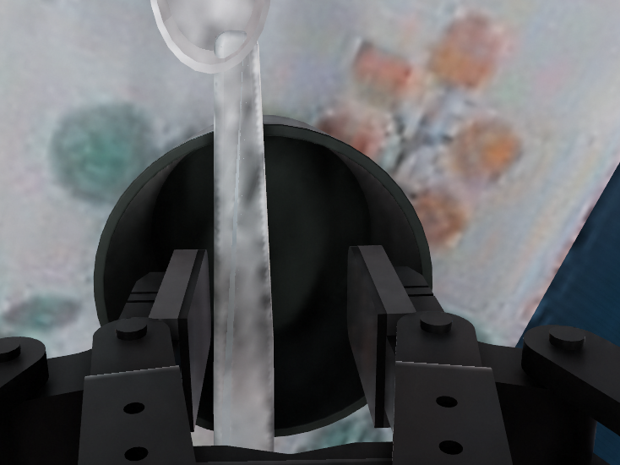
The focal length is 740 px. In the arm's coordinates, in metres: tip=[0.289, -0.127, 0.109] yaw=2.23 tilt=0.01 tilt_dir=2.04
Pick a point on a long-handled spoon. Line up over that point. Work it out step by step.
Long-handled spoon: pixel (210, 19)
Going straight down, the gripper lands at: (272, 221)
Error right in the picture ≈ -0.013 m
Error up in the picture ≈ 0.057 m
Picture right, in the arm's axes = (cos(yaw), sin(yaw)) = (cos(2.23), sin(2.23)) = (-0.612, 0.790)
Picture up, in the arm's axes = (-sin(yaw), cos(yaw)) = (-0.790, -0.612)
Move = error right * picture right + error up * picture up = -0.013 * (-0.612, 0.790) + 0.057 * (-0.790, -0.612) = (-0.037, -0.045) m
Target = tip + move = (0.289, -0.127) + (-0.037, -0.045) = (0.252, -0.172) m
Length of the move = sqrt((-0.037)^2 + (-0.045)^2) = 0.058 m
Lined up before the move (within 0.02 m)? 0.058 >= 0.02, so no
